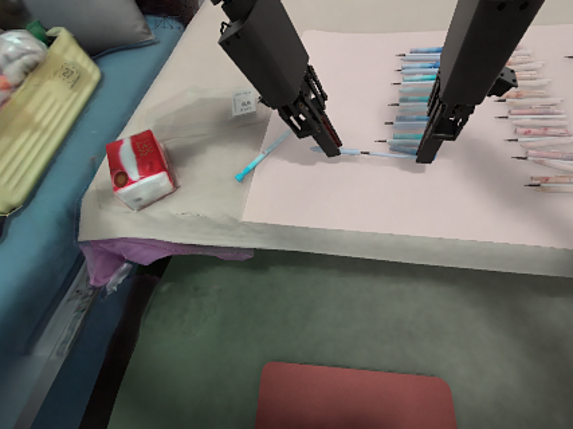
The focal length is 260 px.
the pale pink sheet seen at column 475, row 162 → the clear plastic package seen at column 192, row 115 length: 52.9 centimeters
the spot at column 282, row 36 → the red package seen at column 136, row 189 length: 32.2 centimeters
the spot at column 475, row 73 → the spot at column 337, row 47 length: 47.4 centimeters
the spot at column 23, row 196 → the spot at column 427, row 36 length: 92.6 centimeters
the spot at column 18, row 153 → the spot at column 491, row 122 length: 89.2 centimeters
